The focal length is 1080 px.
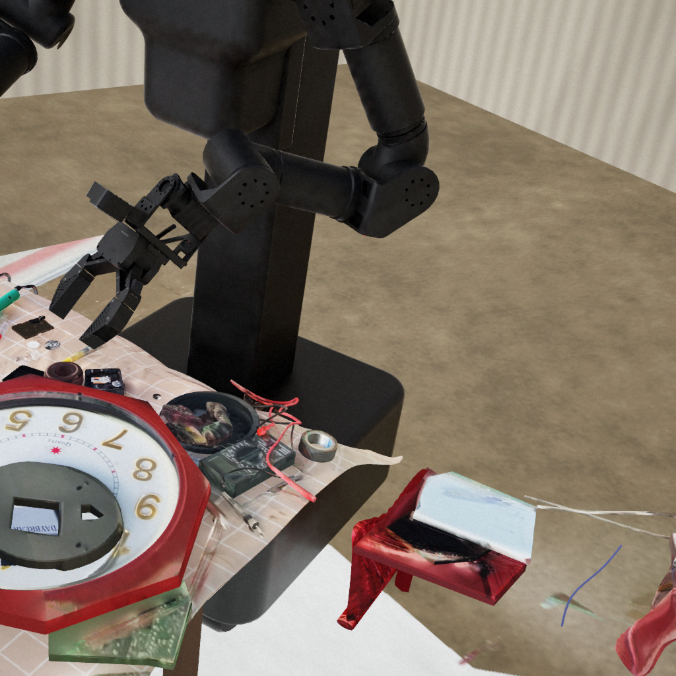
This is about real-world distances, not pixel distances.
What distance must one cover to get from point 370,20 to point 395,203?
258 mm

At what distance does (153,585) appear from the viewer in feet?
4.24

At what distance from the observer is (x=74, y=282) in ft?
5.01

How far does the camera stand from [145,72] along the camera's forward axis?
1658mm

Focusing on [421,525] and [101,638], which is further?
[421,525]

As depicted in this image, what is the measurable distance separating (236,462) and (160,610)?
0.29 m

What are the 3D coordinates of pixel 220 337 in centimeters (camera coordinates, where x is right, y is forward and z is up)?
(-22.0, 202.7, 0.2)

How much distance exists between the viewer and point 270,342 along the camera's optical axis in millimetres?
2052

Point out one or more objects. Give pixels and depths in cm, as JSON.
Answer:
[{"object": "dark round clock cover", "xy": [72, 494], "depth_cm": 137.3}, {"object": "notebook", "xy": [489, 512], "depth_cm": 190.5}, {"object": "patterned cloth rag", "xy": [184, 431], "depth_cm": 157.3}, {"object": "green circuit board", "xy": [166, 621], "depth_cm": 126.7}, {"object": "grey tape roll", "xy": [306, 440], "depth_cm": 161.5}]

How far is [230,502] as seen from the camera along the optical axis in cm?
147.9

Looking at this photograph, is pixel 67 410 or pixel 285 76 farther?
pixel 285 76

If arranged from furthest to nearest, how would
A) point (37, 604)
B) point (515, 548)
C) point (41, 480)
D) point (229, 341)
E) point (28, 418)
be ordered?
point (229, 341)
point (515, 548)
point (28, 418)
point (41, 480)
point (37, 604)

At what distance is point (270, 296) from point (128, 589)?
80.4 cm

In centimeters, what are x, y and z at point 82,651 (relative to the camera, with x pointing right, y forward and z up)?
(-28.7, 121.5, -35.3)

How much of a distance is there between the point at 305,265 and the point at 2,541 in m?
0.93

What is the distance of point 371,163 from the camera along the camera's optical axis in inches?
63.40

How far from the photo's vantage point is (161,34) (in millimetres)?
1590

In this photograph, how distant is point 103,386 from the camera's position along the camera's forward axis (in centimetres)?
168.6
